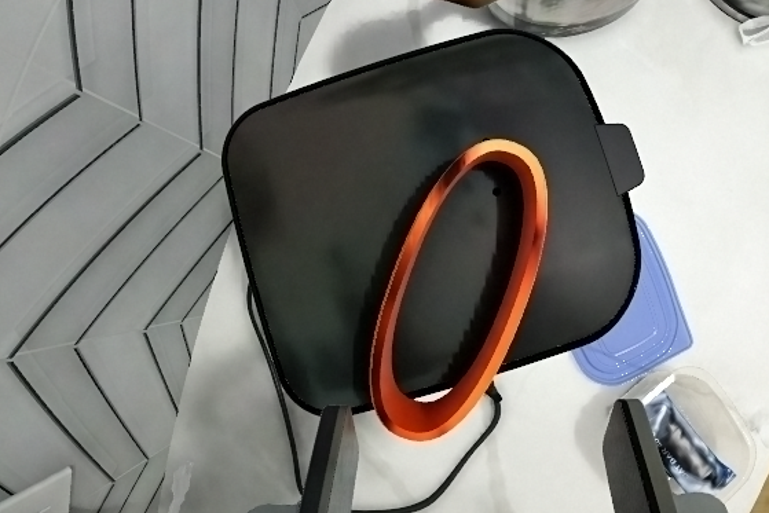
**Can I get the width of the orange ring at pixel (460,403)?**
Around 4.5 cm across.

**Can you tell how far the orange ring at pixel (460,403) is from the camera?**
16.8 cm from the camera.

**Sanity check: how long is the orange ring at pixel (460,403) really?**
Somewhere around 10.9 cm.

